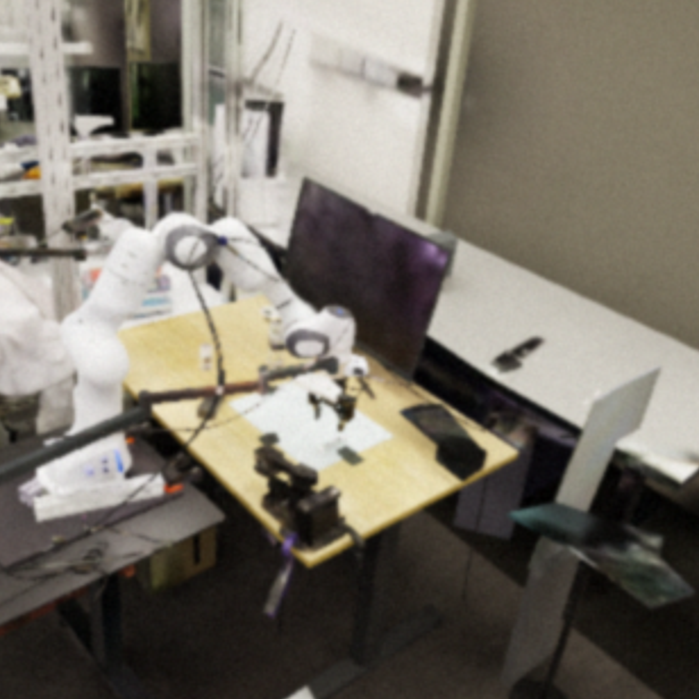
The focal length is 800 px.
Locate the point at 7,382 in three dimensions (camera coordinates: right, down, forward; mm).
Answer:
(-1047, 102, 2475)

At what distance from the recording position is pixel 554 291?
3.418m

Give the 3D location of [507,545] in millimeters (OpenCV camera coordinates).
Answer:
(606, 754, 3034)

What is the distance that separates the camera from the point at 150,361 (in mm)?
2525

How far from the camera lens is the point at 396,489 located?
208.3 centimetres

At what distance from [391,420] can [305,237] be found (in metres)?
0.773

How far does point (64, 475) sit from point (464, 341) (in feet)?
5.051

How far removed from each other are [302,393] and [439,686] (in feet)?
3.279

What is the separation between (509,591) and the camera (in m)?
2.827

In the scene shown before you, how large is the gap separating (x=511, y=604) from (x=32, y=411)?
1928 mm

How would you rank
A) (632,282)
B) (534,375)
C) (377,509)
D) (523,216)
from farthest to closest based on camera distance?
(523,216) → (632,282) → (534,375) → (377,509)

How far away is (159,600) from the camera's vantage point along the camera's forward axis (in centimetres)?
265.5

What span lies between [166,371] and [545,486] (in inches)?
68.62

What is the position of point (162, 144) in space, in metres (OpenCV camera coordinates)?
(-0.656, -0.720, 2.820)

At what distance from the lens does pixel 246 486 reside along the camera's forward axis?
2037 millimetres

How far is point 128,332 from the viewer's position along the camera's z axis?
2676mm

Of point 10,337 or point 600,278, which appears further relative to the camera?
point 600,278

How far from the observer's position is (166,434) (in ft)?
11.344

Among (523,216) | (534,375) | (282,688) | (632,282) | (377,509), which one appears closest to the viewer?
(377,509)

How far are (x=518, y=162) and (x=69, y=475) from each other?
2457mm

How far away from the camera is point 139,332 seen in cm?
268.3

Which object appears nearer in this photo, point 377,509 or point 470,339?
point 377,509

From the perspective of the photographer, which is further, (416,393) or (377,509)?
(416,393)
